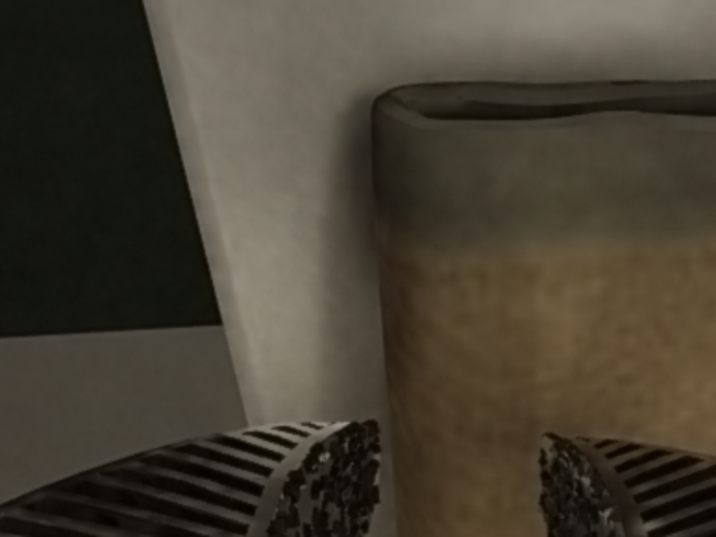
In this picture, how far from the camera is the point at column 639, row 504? 15.4 centimetres
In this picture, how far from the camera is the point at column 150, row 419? 137.5 centimetres
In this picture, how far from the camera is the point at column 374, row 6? 17.1 centimetres
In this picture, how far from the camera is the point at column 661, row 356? 18.2 centimetres
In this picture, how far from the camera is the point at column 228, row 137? 18.1 centimetres
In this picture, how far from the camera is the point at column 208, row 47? 17.4 centimetres
